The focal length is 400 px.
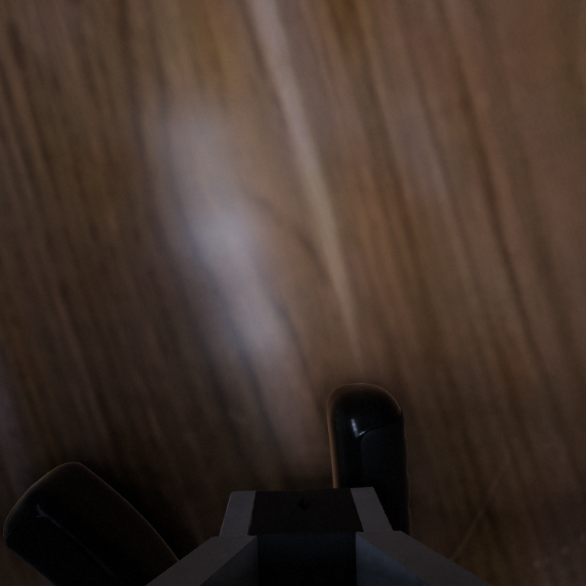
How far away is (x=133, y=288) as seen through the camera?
115 millimetres

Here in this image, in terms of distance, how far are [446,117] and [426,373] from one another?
0.244 feet

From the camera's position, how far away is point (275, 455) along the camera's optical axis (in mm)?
115

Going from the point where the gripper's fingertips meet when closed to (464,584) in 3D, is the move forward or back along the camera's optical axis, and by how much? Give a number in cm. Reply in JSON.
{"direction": "back", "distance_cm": 3.3}

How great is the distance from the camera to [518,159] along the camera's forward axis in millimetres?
114

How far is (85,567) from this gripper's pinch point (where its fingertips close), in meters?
0.053

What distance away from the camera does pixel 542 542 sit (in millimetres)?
116

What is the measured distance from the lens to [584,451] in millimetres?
116

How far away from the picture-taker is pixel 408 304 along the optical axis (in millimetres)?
115

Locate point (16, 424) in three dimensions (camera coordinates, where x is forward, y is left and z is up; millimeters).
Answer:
(115, 81, -38)

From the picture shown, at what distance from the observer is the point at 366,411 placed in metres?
0.094

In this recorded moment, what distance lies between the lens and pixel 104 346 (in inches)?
4.52

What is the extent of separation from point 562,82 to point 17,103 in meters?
0.158

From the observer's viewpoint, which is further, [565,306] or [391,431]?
[565,306]

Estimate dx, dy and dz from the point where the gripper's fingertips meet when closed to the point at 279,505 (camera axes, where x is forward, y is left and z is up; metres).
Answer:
(-0.010, 0.005, 0.009)

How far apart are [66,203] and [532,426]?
5.91 inches

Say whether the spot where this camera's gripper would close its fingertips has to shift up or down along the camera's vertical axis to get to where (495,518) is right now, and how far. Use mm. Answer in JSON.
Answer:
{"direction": "down", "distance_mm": 18}

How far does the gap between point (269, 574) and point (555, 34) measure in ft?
0.501

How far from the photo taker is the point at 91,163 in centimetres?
11.4

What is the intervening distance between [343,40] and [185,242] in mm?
74

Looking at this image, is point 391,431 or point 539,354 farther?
point 539,354

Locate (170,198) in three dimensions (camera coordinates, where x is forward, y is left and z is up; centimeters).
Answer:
(11.4, 3.5, 2.7)

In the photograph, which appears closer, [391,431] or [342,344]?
[391,431]

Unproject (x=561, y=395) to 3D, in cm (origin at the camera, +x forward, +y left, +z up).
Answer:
(11.5, -7.8, -3.0)

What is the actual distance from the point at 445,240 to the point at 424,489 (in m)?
0.073
